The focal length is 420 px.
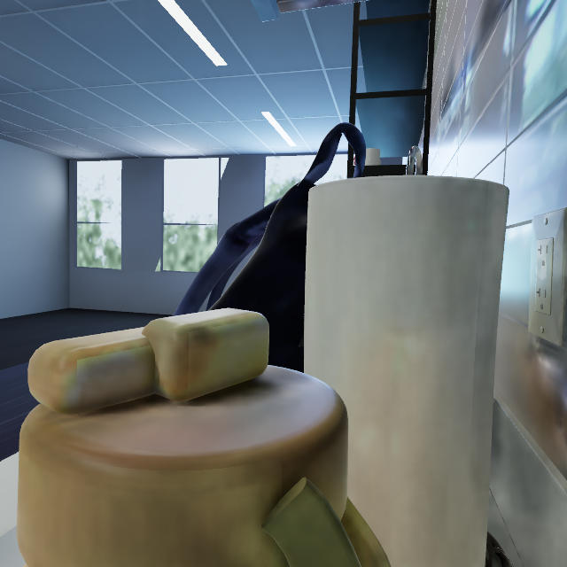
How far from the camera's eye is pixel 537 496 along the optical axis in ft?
1.15

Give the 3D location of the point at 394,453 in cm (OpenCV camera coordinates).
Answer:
(7.1, 10.8, 26.5)

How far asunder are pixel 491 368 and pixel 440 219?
113 millimetres

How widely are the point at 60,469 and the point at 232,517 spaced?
0.102ft

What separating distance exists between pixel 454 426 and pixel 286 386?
19.6cm

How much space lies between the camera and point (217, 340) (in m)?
0.10

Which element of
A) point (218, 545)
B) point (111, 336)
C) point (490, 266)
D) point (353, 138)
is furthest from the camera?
point (353, 138)

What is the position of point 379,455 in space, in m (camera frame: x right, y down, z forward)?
(0.062, 0.111, 0.268)

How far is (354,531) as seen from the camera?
0.411ft

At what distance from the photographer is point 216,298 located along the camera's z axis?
827 millimetres

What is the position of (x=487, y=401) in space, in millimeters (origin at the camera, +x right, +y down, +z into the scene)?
(139, 80, 282)

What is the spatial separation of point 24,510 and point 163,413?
0.03 metres

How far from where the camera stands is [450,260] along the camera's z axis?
0.25 m

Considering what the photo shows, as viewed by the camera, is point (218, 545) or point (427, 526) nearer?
point (218, 545)

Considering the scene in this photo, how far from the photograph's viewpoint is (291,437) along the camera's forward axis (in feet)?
0.27

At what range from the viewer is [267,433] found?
8.3cm

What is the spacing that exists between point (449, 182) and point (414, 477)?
184 millimetres

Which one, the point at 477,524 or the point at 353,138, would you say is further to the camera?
the point at 353,138

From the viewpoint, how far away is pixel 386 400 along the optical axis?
0.26 meters

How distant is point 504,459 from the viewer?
44.7cm

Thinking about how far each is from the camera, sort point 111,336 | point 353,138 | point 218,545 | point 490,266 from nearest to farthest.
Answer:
point 218,545 → point 111,336 → point 490,266 → point 353,138

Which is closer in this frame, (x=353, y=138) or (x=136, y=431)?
(x=136, y=431)

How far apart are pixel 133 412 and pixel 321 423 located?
0.137 feet
